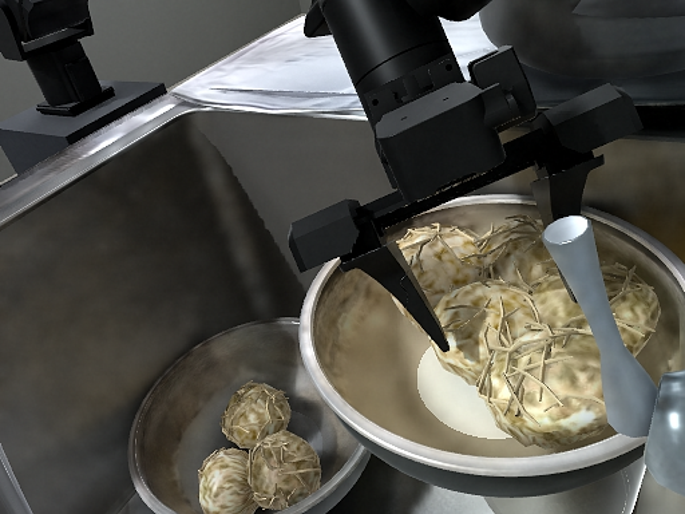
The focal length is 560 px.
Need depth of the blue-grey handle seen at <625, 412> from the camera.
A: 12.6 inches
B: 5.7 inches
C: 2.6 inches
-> B
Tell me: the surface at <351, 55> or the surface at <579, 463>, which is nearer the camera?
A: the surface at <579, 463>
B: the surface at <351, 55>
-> A
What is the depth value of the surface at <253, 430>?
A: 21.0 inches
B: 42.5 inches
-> A
